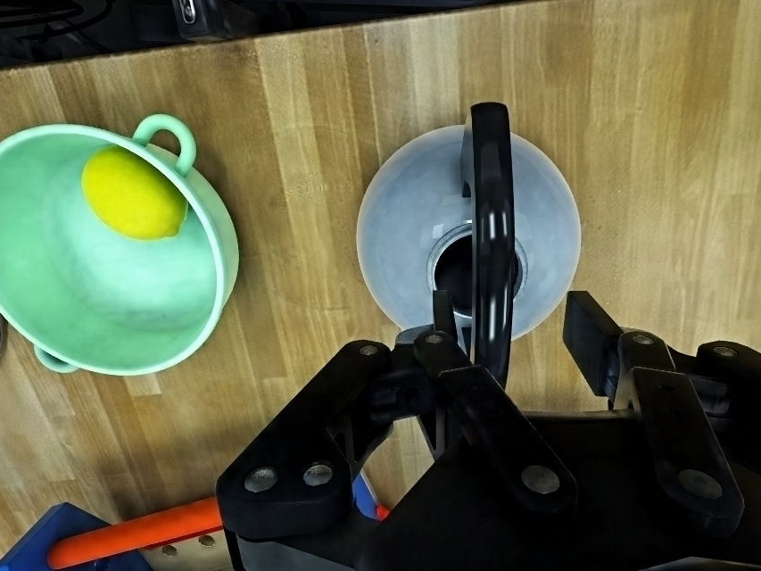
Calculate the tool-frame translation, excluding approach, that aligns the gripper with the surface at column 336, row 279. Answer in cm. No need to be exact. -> 9 cm to the left, then 4 cm down
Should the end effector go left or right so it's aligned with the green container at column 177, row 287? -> Left
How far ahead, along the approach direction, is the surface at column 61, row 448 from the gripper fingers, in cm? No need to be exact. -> Roughly 13 cm
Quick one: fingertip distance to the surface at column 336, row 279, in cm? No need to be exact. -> Roughly 17 cm
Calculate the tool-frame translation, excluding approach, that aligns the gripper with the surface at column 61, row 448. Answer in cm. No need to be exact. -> 35 cm to the left, then 20 cm down
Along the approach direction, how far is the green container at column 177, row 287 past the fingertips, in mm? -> Roughly 131 mm
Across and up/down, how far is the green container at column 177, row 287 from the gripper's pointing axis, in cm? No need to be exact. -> 21 cm to the left, then 5 cm down
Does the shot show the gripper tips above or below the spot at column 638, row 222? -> Below
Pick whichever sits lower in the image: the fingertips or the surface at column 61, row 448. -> The surface at column 61, row 448
